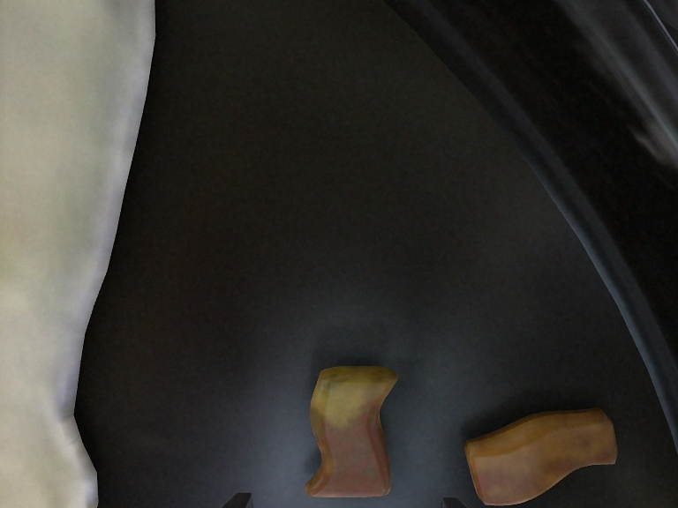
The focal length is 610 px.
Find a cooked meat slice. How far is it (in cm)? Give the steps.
Position in the image: (358, 423)
Opposite edges: (312, 429), (383, 433)
Size in pixels = sqrt((383 - 312)^2 + (433 - 429)^2) = 71 px
Physical size ≈ 1.5 cm
Distance from the camera = focal length * physical size / size in pixels = 610 * 1.5 / 71 = 12.9 cm
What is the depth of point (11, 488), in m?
0.124
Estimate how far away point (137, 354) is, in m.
0.124
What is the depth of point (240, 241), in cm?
11.8
